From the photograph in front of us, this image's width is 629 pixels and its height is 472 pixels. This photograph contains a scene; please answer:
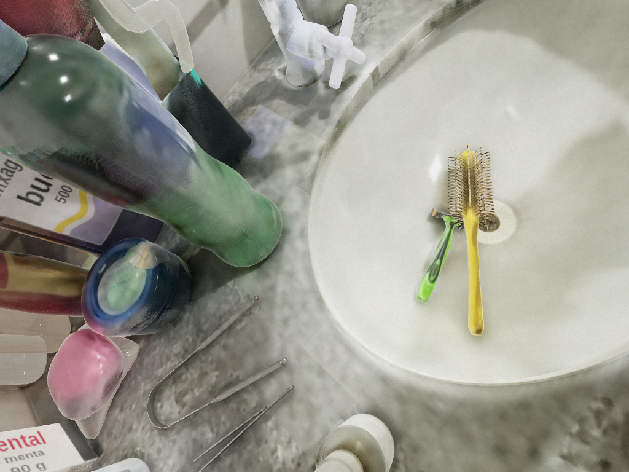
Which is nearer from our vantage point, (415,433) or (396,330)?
(415,433)

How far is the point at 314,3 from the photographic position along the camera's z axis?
310 mm

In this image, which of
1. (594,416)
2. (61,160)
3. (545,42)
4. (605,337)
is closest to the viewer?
(61,160)

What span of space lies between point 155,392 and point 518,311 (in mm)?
316

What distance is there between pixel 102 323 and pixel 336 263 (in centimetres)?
19.5

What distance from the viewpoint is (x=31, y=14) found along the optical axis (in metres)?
0.137

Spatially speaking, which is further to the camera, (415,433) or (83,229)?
(83,229)

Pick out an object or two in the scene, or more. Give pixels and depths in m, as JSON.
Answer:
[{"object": "yellow round brush", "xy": [475, 308], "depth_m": 0.278}, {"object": "pink soap", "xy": [78, 387], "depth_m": 0.251}, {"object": "green bottle", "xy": [150, 157], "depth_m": 0.150}, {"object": "green razor", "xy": [434, 269], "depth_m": 0.321}]

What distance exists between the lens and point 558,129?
0.343m

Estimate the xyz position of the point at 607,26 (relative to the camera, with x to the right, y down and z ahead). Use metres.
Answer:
(0.271, -0.195, 0.301)

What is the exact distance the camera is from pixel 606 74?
0.314 metres

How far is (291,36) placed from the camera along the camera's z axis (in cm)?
27.5

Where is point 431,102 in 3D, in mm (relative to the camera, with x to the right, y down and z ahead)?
(131, -150, 363)

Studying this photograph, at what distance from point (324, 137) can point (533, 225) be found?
0.788ft

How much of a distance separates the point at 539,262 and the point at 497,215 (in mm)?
74

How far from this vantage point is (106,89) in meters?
0.128

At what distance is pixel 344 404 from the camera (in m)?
0.216

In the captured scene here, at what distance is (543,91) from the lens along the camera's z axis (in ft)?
1.138
